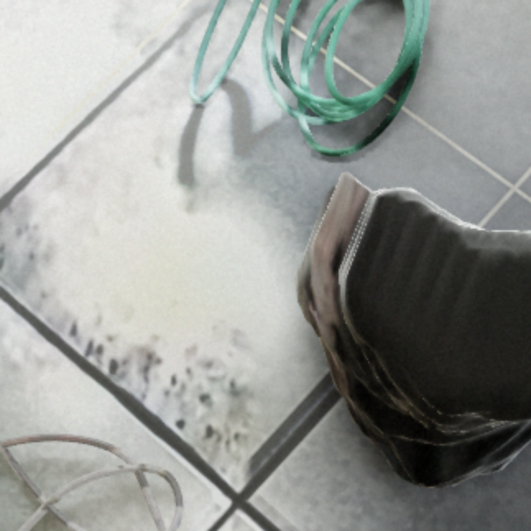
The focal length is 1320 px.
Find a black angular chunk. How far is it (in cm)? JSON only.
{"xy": [449, 291], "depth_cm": 109.4}
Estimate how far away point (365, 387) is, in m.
1.195
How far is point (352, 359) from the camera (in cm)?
119.7
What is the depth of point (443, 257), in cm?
113.4
